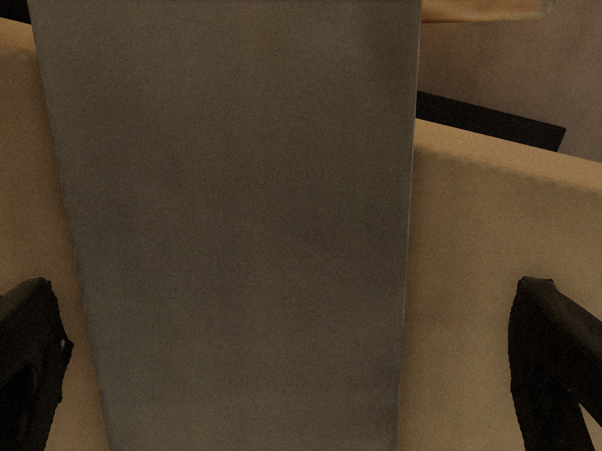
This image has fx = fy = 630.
the spot at pixel column 475, row 86 depth: 858 millimeters
closest between the spot at pixel column 562, row 66 and the spot at pixel column 315, row 424: the spot at pixel column 315, row 424
the spot at pixel column 106, row 355/the spot at pixel column 586, row 54 farther from lens: the spot at pixel column 586, row 54
Euclidean distance the spot at pixel column 580, row 131 to the spot at pixel column 106, row 355: 906 millimeters
